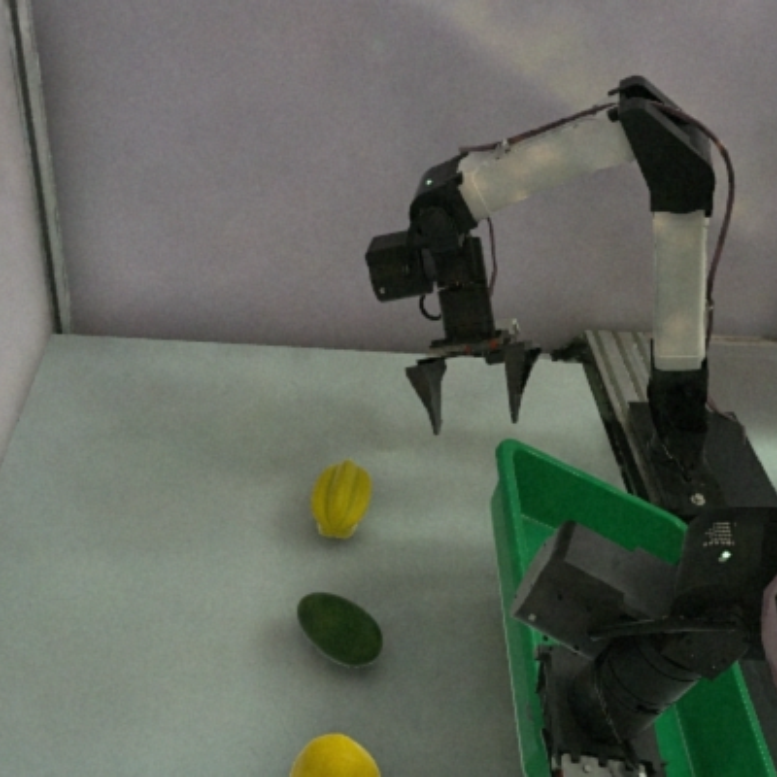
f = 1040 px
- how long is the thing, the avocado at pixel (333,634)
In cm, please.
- 9.4 centimetres
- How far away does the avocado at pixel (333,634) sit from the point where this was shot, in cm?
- 97.0 centimetres
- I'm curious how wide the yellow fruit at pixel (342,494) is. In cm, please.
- 6.2 centimetres
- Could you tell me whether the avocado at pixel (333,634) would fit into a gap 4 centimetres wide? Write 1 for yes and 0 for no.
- 0
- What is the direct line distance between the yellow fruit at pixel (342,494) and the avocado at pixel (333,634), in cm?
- 18.2 centimetres
